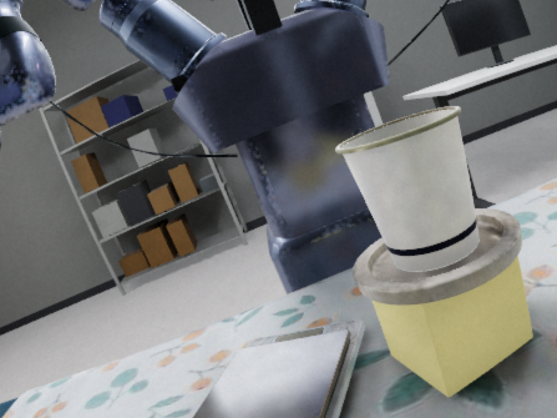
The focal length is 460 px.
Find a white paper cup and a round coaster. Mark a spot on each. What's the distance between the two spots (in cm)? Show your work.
White paper cup: pixel (433, 228), depth ≈ 23.2 cm
Round coaster: pixel (431, 286), depth ≈ 21.8 cm
Gap in the image plane ≈ 2.8 cm
Depth gap = 23.2 - 21.8 = 1.4 cm
Straight-line distance = √(gap in the image plane² + depth gap²) = √(2.8² + 1.4²) = 3.1 cm
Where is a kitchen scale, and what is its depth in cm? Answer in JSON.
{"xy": [294, 372], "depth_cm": 30.2}
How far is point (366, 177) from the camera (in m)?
0.235
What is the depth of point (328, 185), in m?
0.634
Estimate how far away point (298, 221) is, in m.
0.641
